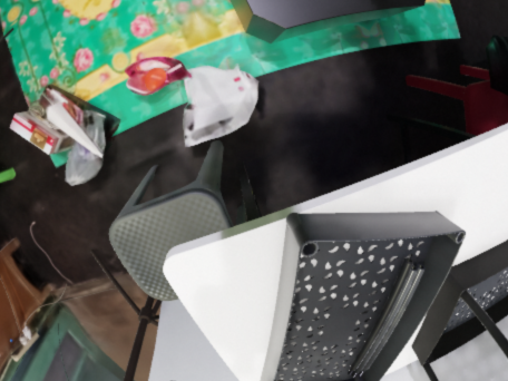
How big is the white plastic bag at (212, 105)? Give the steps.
True size ≈ 21.7 cm
Edges: (184, 107), (257, 102)
Size in pixels = √((257 - 184)² + (107 - 102)²) = 73 px
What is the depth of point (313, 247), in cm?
19.0
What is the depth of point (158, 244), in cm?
55.1
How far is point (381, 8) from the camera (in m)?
0.463
